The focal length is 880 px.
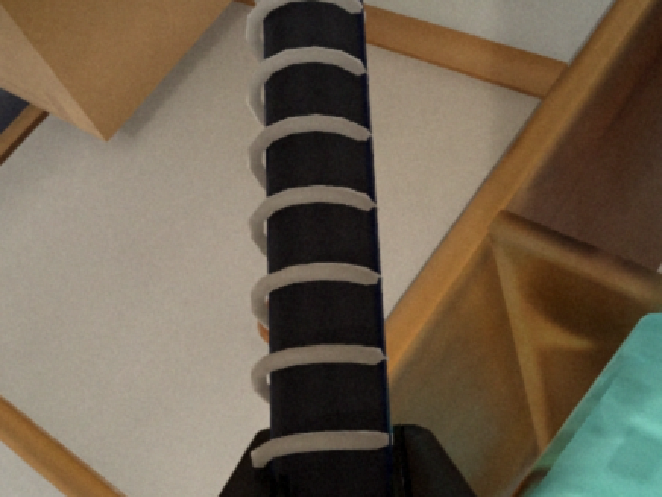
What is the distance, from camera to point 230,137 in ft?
1.359

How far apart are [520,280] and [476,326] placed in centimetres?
2.8

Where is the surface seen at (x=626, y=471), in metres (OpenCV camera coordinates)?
(0.092, 0.069, 0.273)

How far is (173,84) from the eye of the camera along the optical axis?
0.446 m

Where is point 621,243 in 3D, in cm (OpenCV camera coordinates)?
(16.6, -0.3, 50.1)

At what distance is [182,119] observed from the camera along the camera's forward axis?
1.412 feet

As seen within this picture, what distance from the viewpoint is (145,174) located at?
417 millimetres

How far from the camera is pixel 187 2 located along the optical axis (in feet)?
1.400

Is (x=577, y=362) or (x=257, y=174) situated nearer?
(x=257, y=174)

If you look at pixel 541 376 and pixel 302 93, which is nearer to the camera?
pixel 302 93

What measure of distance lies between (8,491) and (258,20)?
0.961 ft

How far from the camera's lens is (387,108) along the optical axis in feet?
1.299

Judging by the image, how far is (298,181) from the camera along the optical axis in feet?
0.312

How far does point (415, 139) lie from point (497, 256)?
0.212 ft

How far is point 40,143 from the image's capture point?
17.74 inches

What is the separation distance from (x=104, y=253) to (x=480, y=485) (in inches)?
9.12

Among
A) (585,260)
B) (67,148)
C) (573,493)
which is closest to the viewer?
(573,493)
